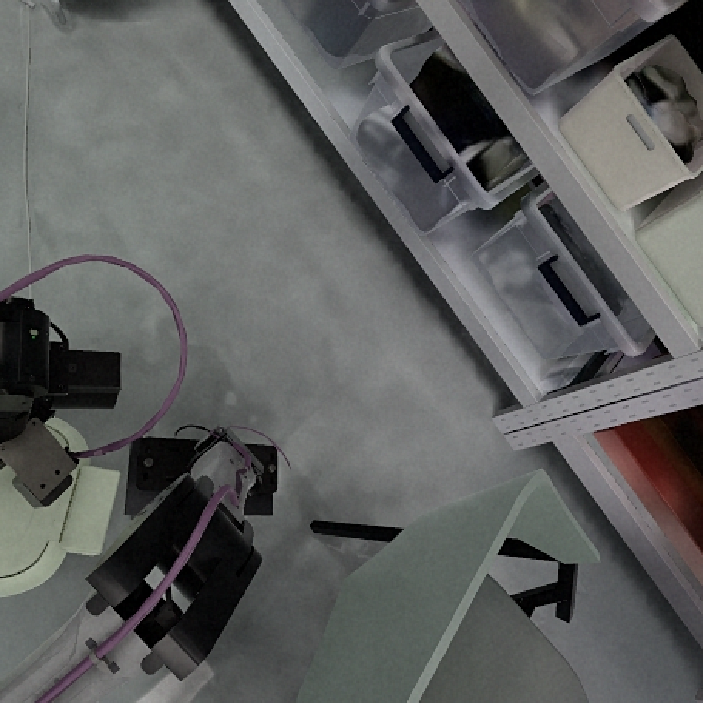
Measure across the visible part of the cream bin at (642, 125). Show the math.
Real size: about 24.6 cm
Edge pixels: (610, 73), (687, 180)
Size in pixels = sqrt((687 - 610)^2 + (180 - 73)^2) = 132 px
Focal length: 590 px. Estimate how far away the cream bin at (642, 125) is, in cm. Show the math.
Depth = focal length * real size / size in pixels = 590 * 24.6 / 132 = 110.0 cm
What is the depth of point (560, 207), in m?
1.552
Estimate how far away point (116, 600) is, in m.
0.369
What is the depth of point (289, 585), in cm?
123.7
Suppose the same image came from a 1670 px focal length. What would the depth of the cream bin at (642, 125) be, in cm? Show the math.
Depth = focal length * real size / size in pixels = 1670 * 24.6 / 132 = 311.2 cm
